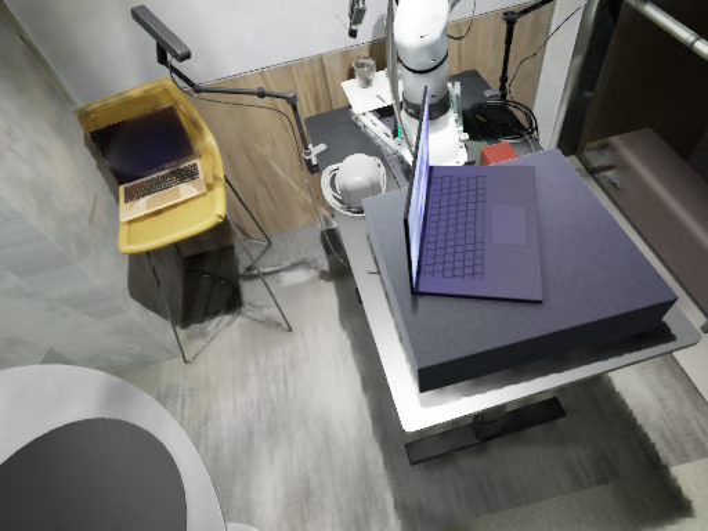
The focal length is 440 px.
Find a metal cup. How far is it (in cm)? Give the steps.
Pixel: (362, 73)
Edge pixels: (364, 57), (364, 88)
Apparent span = 88 - 57 = 31 px
Physical span ≈ 9.8 cm
Distance from the camera = focal length · physical span / apparent span = 440 · 9.8 / 31 = 139.1 cm
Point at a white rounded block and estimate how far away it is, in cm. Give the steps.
Pixel: (360, 184)
Edge pixels: (337, 181), (380, 181)
Apparent span = 380 - 337 = 43 px
Physical span ≈ 10.7 cm
Distance from the camera = focal length · physical span / apparent span = 440 · 10.7 / 43 = 109.5 cm
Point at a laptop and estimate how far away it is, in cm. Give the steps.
Pixel: (162, 144)
Edge pixels: (112, 174), (193, 145)
Apparent span = √((193 - 112)² + (174 - 145)²) = 86 px
Physical span ≈ 30.6 cm
Distance from the camera = focal length · physical span / apparent span = 440 · 30.6 / 86 = 156.6 cm
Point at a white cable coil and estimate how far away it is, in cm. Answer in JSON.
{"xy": [325, 180], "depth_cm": 124.6}
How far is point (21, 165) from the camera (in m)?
1.292
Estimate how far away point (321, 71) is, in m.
1.733
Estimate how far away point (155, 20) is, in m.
1.030
